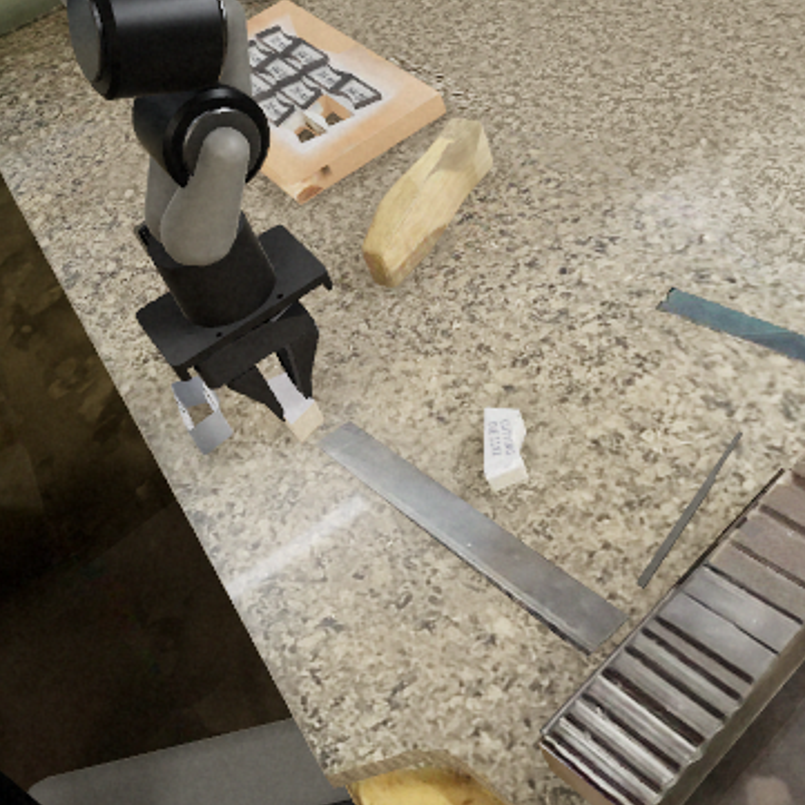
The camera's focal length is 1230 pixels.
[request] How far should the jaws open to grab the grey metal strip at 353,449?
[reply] 2.9 centimetres
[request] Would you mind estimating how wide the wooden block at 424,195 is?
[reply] 4.7 centimetres
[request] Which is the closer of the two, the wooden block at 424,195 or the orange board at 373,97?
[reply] the wooden block
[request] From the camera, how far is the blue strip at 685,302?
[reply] 76.4 centimetres
